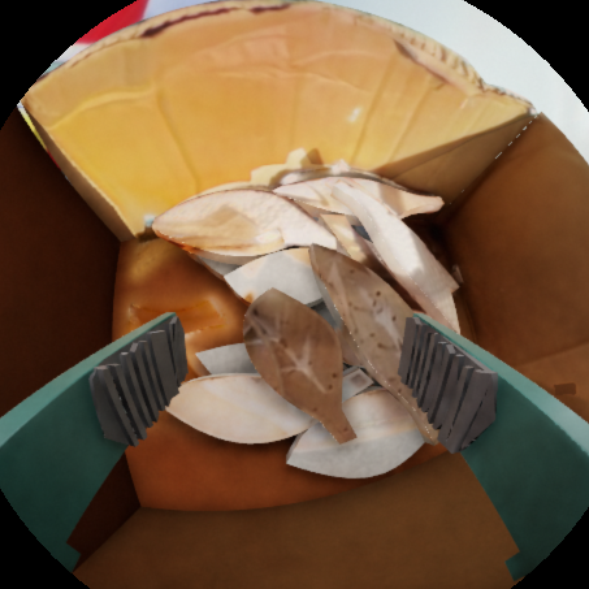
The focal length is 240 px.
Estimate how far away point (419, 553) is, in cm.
5.3
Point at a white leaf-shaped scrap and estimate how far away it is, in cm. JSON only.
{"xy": [389, 229], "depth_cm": 12.5}
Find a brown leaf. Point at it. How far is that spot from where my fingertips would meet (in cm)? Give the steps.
Where the fingertips would meet: at (293, 347), depth ≈ 8.2 cm
Brown leaf: at (294, 359), depth ≈ 10.4 cm
Ahead = object depth − fingertip depth = 10.4 − 8.2 = 2.2 cm
Right of the fingertips ≈ 0.0 cm
Down from the fingertips ≈ 0.9 cm
Distance = √(ahead² + right² + down²) = √(2.2² + 0.0² + 0.9²) = 2.4 cm
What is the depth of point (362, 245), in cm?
13.1
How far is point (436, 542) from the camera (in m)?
0.055
